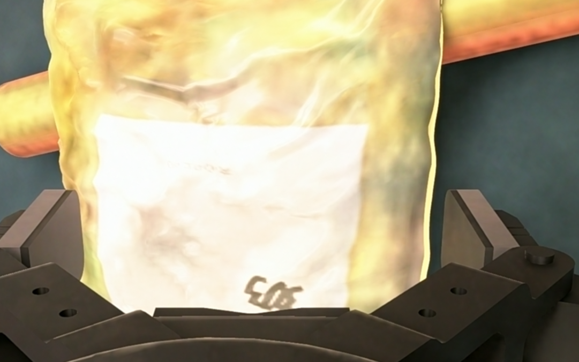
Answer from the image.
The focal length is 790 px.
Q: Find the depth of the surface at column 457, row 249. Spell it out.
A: Seven inches.
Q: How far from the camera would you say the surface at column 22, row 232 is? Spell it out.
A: Six inches.
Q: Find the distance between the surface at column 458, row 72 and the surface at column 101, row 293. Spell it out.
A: Five inches.
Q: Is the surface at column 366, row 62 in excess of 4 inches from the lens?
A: Yes.
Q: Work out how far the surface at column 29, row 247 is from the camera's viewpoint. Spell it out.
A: Six inches.
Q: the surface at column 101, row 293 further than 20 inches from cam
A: No.
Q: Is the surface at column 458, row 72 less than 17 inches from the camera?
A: Yes.
